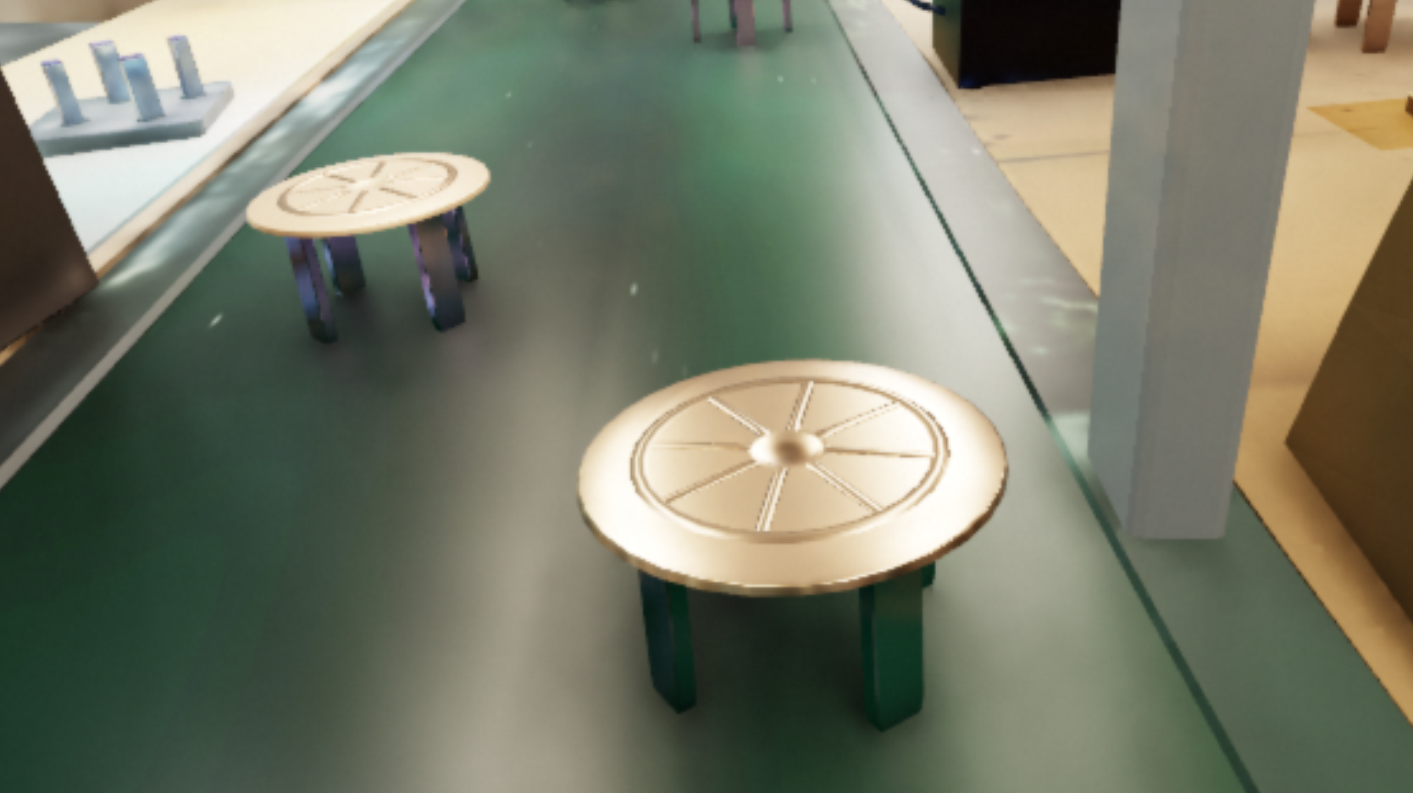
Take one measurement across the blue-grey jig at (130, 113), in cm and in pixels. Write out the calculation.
Actual size: about 6.3 cm
Edges: (124, 56), (135, 147)
Size in pixels = sqrt((135 - 124)^2 + (147 - 56)^2) = 92 px
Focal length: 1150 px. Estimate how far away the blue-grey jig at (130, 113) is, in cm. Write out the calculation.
Depth = focal length * actual size / size in pixels = 1150 * 6.3 / 92 = 78.8 cm
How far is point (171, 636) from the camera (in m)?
0.346
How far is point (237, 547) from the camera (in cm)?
38.4
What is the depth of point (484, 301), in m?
0.549
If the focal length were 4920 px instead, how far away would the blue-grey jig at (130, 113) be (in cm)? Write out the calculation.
Depth = focal length * actual size / size in pixels = 4920 * 6.3 / 92 = 336.9 cm
